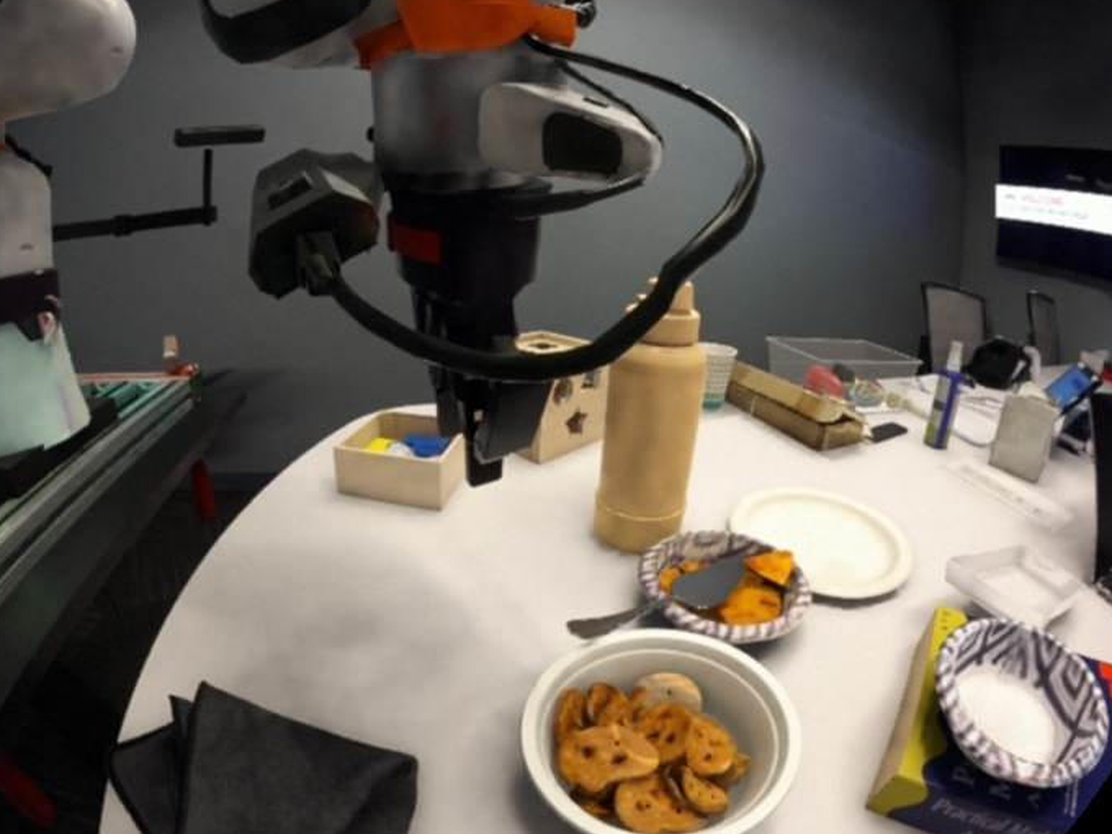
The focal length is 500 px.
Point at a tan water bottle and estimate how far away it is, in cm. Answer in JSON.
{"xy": [643, 443], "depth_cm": 42.4}
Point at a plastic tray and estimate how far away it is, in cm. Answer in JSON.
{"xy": [1003, 582], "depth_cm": 28.7}
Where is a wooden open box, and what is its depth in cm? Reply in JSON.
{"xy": [354, 463], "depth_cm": 54.4}
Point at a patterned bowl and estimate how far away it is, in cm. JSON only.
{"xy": [980, 666], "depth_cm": 19.0}
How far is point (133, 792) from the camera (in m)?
0.166
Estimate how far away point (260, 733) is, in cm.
21.5
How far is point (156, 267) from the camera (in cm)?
161.4
